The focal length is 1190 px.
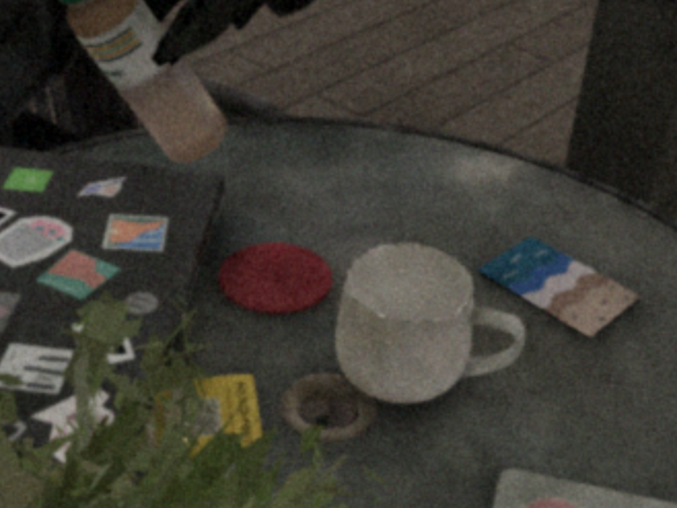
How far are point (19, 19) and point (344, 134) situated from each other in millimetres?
332

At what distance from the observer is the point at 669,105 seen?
3.704ft

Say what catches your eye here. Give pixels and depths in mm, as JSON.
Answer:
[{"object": "red round coaster", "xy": [287, 278], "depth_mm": 941}, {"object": "white mug", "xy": [402, 342], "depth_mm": 781}, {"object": "colorful card", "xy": [542, 278], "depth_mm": 960}]

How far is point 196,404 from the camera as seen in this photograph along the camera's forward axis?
497 millimetres

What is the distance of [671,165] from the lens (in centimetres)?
121.3

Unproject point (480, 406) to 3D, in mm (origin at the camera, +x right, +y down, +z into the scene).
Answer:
(102, 109, 840)

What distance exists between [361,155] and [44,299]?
1.154ft

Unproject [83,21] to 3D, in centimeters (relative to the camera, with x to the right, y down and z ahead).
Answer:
(-17.3, -15.8, 84.2)

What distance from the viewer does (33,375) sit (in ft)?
2.64

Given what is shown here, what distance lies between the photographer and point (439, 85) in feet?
9.17

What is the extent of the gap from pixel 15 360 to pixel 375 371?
242 millimetres

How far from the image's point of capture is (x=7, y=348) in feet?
2.71

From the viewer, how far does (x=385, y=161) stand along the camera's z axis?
1097mm

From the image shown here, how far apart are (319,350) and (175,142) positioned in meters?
0.19

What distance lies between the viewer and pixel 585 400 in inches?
33.47
